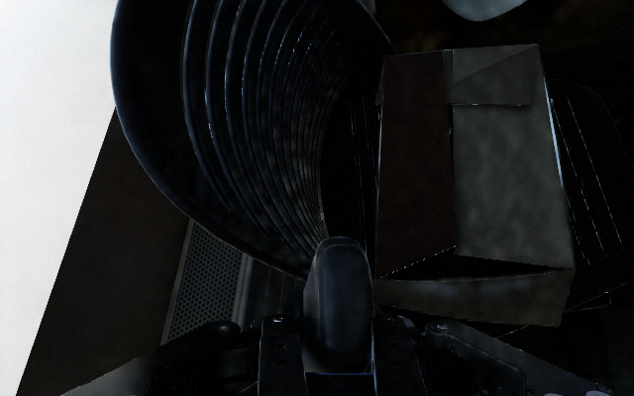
Question: How much depth separates the surface at (7, 355) from the cardboard box seen at (503, 179)? Give it in inches.
Answer: about 5.6 inches

Question: How much distance separates the camera from the surface at (598, 36)? Give it in inches.
Answer: about 29.2 inches

Question: 10 inches — is the surface at (143, 299) closer than that to the camera? True or false?
Answer: false

Question: Camera distance of the surface at (170, 185)? Give it in inches.
Answer: about 9.3 inches

